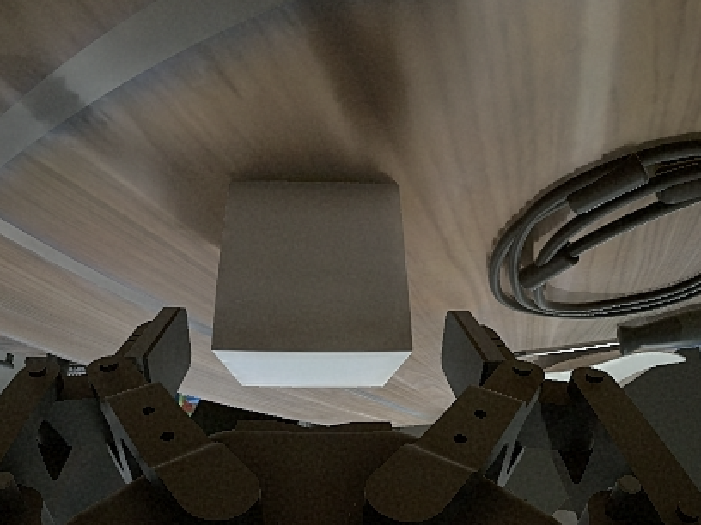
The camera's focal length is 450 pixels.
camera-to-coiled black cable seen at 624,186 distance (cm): 15
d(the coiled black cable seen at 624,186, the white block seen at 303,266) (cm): 12
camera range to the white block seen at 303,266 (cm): 15
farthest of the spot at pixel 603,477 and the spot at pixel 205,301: spot at pixel 205,301
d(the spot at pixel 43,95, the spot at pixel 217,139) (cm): 6
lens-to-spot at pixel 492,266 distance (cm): 23
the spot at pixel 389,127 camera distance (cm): 14
